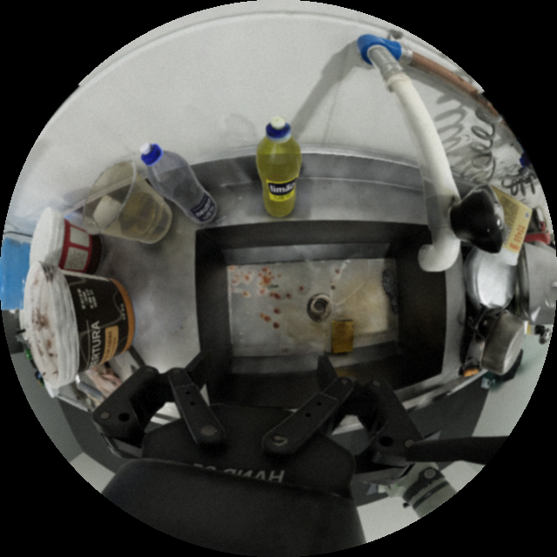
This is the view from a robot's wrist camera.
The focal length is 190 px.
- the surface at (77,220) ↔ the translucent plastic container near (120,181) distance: 30.4 cm.
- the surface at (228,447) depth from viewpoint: 5.0 cm.
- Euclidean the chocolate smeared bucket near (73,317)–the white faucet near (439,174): 44.4 cm.
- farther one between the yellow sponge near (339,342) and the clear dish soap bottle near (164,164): The yellow sponge.
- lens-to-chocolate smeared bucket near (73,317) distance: 17.3 cm.
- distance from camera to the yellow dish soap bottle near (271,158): 19.3 cm.
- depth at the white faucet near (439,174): 7.2 cm.
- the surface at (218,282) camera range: 51.9 cm.
